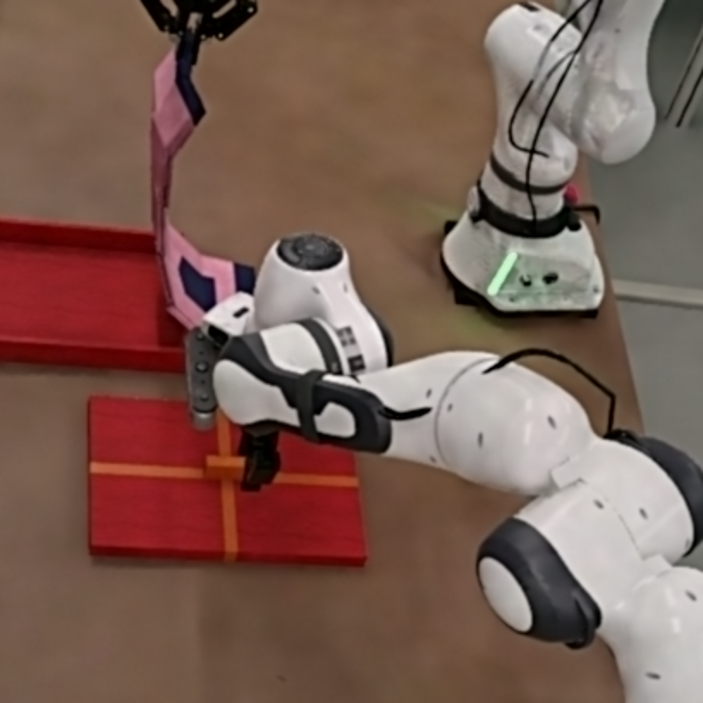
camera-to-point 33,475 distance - 2.21 meters
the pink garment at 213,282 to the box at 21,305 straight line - 0.25 meters
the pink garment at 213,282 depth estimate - 2.44 meters
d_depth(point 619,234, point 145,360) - 1.49 meters
